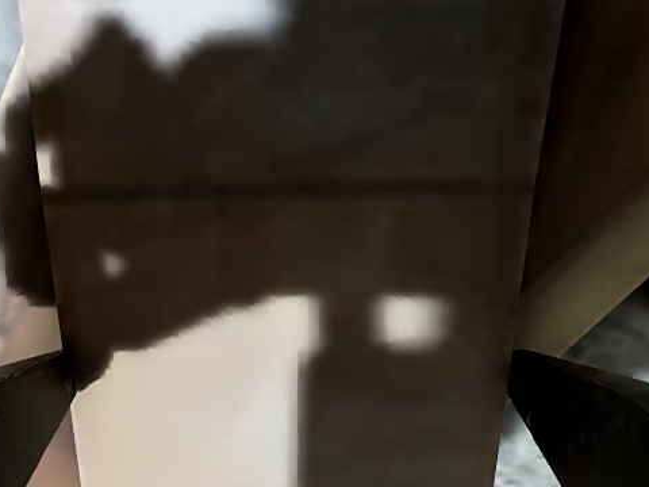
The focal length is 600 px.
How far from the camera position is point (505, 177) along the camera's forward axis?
0.08 m

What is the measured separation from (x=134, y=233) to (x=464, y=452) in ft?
0.23

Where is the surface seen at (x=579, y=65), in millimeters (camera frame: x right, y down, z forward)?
(35, -25, 87)

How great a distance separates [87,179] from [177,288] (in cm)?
2.1

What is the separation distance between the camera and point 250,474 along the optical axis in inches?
4.38

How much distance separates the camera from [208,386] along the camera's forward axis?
10.0cm

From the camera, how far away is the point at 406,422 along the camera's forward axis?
0.11 m

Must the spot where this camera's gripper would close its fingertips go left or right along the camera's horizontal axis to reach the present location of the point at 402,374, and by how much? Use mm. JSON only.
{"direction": "right", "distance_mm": 19}

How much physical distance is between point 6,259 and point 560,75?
0.09 meters

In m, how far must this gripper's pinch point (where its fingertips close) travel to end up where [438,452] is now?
0.03

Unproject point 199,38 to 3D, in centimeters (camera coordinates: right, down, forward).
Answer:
(-1.5, -2.5, 7.2)

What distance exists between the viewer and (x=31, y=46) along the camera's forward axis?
0.07 metres

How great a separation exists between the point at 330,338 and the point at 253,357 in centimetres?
1.3

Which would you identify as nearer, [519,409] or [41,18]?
[41,18]

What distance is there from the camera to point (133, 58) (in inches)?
2.88

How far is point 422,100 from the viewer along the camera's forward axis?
0.08 meters

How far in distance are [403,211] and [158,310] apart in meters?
0.04

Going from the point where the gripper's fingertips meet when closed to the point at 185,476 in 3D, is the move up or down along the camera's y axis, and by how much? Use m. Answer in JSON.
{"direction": "down", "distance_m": 0.023}

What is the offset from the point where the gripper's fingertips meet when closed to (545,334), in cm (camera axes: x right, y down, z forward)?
(4.5, -0.4, 0.4)

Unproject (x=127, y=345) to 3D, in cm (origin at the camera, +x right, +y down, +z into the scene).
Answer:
(-3.2, 1.6, 9.5)

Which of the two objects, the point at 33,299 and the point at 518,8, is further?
the point at 33,299

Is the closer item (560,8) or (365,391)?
(560,8)

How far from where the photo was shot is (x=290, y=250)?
0.288 ft

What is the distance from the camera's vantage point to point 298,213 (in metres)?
0.09
